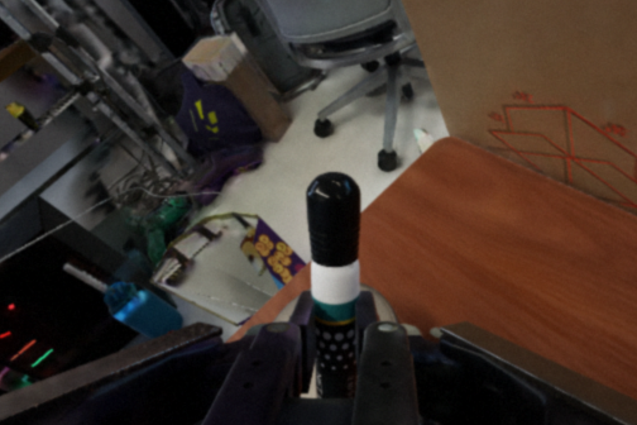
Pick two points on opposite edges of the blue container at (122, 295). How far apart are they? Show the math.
Physical size: about 11.0 cm
Endpoints: (111, 314), (131, 282)
Apparent size = sqrt((131 - 111)^2 + (314 - 282)^2) = 38 px
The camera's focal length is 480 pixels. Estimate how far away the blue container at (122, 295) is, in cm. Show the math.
Distance from the camera = focal length * physical size / apparent size = 480 * 11.0 / 38 = 138.9 cm
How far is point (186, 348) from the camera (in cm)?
11.9
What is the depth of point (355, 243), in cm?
15.5
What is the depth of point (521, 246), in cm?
33.4
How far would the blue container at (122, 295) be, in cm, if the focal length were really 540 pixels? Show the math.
Distance from the camera = focal length * physical size / apparent size = 540 * 11.0 / 38 = 156.3 cm
